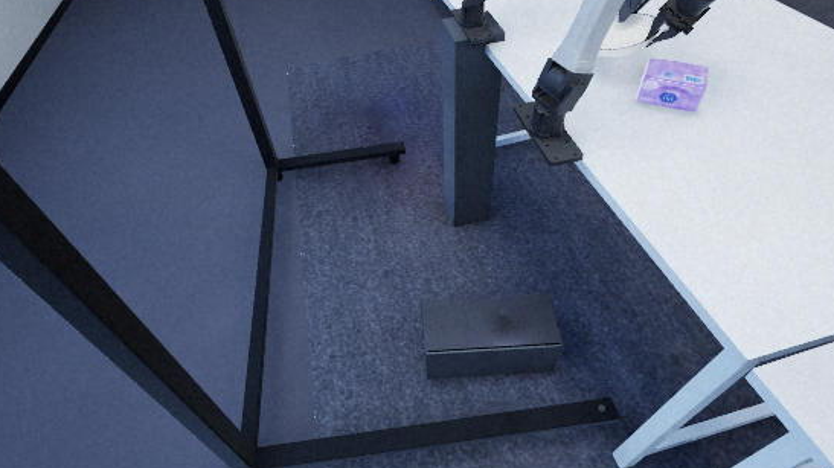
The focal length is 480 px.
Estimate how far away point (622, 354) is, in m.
1.45
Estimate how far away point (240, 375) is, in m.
1.53
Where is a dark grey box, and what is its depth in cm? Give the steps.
Location: (493, 334)
Endpoints: (423, 341), (559, 332)
Size in the image = √((559 - 423)² + (341 - 332)²) = 136 px
True size ≈ 37.5 cm
Distance from the camera = focal length · true size / size in the image = 480 · 37.5 / 136 = 132.4 cm
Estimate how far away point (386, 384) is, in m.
1.46
